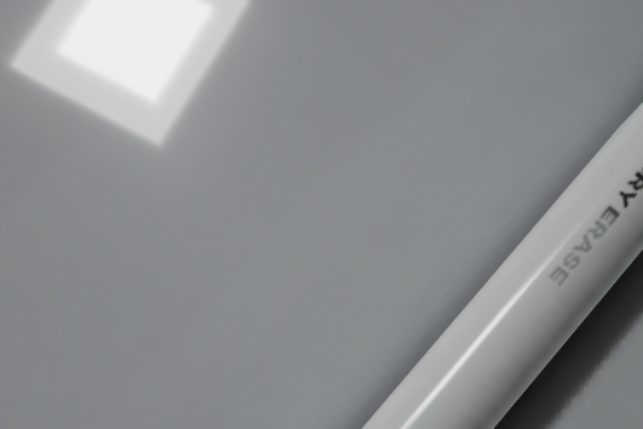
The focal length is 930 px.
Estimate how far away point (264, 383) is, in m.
0.19
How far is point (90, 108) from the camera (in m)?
0.20
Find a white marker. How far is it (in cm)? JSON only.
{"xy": [601, 249], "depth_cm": 17.0}
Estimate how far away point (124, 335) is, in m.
0.19
